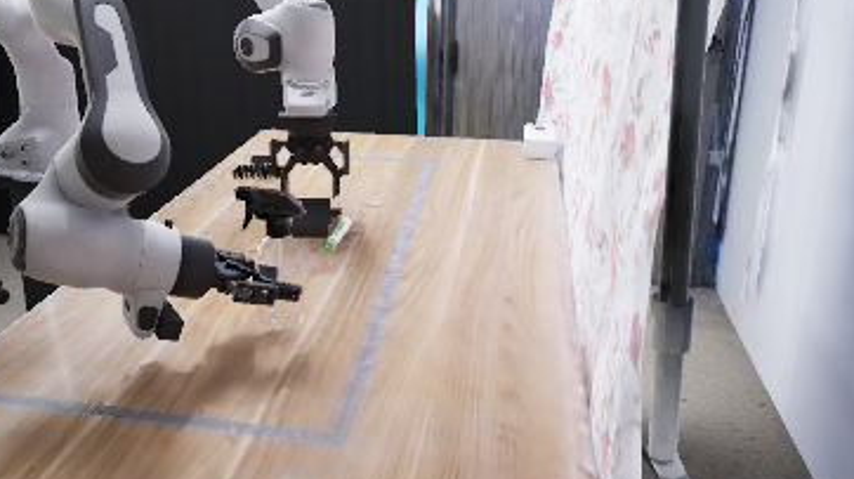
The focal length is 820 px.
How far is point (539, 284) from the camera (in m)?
1.211
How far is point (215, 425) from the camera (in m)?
0.879
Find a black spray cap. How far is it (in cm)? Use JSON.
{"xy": [260, 201], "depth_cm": 102.1}
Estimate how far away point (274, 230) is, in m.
1.018
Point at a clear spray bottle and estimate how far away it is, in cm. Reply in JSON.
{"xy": [270, 265], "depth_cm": 101.8}
